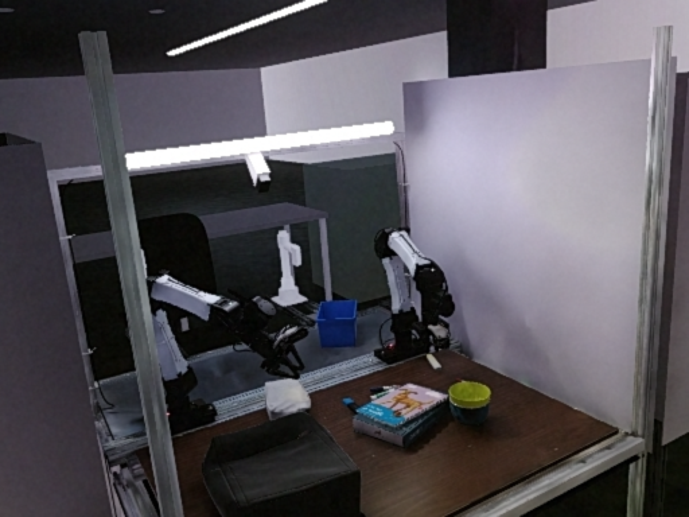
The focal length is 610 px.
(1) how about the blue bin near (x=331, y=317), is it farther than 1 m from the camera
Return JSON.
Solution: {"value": true}
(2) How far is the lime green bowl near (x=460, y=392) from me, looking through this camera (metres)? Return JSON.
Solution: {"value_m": 1.75}
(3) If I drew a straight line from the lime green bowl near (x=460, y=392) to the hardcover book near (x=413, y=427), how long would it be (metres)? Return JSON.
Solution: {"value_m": 0.20}
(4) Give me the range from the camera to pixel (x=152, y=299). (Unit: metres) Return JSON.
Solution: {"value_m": 1.70}
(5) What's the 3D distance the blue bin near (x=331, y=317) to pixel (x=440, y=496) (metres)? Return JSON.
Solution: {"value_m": 1.12}
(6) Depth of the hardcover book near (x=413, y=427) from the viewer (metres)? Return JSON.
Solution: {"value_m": 1.63}
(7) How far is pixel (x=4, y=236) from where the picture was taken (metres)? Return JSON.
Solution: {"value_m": 0.77}
